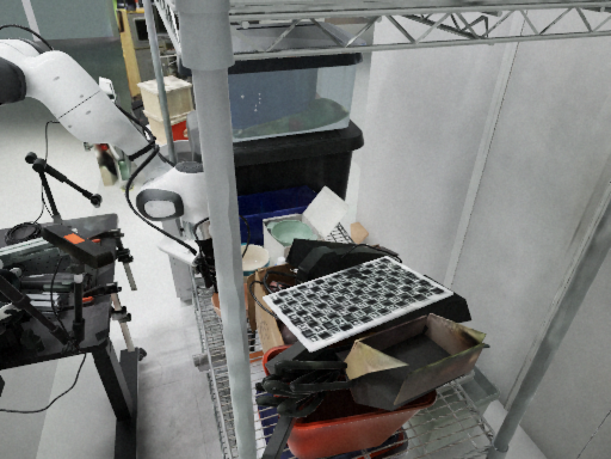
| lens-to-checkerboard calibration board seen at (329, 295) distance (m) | 0.82 |
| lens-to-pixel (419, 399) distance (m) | 0.79 |
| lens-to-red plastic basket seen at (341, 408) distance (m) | 0.81 |
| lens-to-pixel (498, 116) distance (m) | 1.52 |
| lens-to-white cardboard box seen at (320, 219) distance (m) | 1.29 |
